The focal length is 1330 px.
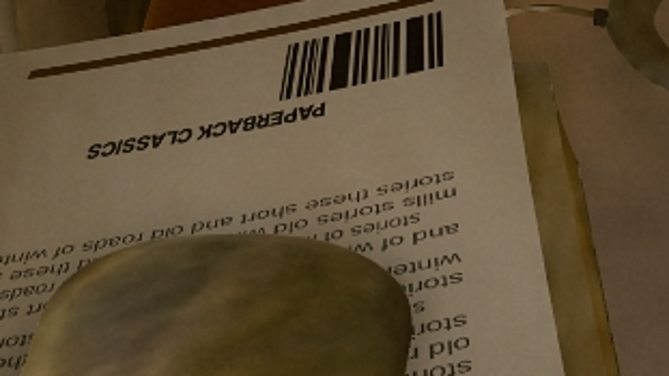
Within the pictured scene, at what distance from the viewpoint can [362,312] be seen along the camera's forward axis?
17.1cm

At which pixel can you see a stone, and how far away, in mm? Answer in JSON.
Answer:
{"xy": [250, 349], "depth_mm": 164}

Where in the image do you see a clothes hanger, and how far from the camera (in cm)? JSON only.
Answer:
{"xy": [642, 1], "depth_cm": 52.0}

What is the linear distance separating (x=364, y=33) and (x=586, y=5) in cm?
36.3

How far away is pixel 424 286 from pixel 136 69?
0.327 ft

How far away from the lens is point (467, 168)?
0.657ft

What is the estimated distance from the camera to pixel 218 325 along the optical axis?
168 millimetres

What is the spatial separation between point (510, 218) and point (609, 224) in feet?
0.944

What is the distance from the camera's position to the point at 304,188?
209 millimetres

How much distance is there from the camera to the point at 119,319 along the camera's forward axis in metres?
0.171

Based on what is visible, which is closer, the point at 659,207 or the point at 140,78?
the point at 140,78

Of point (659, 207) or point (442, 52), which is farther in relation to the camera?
point (659, 207)

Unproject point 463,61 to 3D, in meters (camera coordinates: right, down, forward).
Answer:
(0.022, -0.022, 0.228)

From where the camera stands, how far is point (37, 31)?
429mm

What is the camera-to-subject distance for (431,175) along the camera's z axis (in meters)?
0.202

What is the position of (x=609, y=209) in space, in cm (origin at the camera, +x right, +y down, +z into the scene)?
(9.8, 0.8, 47.1)

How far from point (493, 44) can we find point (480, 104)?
2.0 cm

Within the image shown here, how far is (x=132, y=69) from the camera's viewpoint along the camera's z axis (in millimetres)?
258
